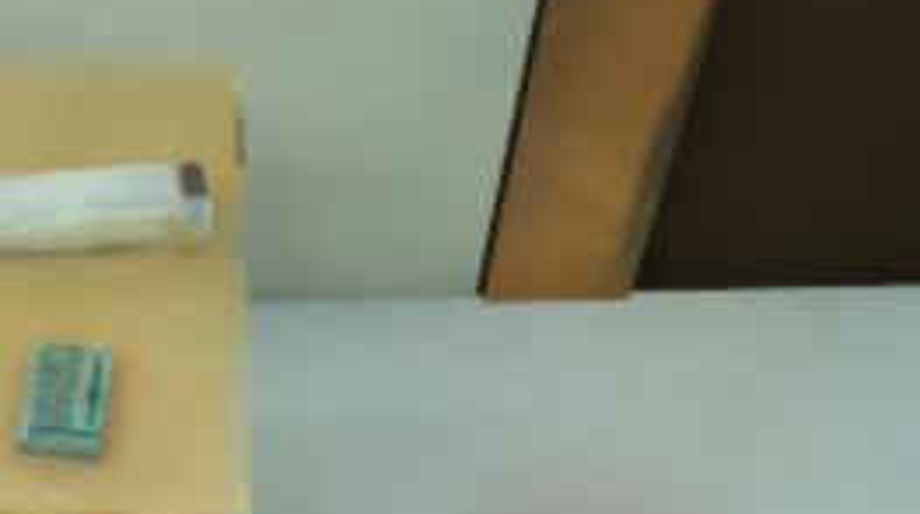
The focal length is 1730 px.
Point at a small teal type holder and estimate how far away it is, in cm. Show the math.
Position in the image: (57, 386)
Opposite edges: (24, 395), (104, 407)
Apparent size = √((104 − 24)² + (407 − 395)²) = 81 px
Physical size ≈ 7.0 cm
Depth = focal length × physical size / apparent size = 1730 × 7.0 / 81 = 149.5 cm
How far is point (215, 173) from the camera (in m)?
1.736
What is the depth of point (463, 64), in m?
2.182
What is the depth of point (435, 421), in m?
2.355
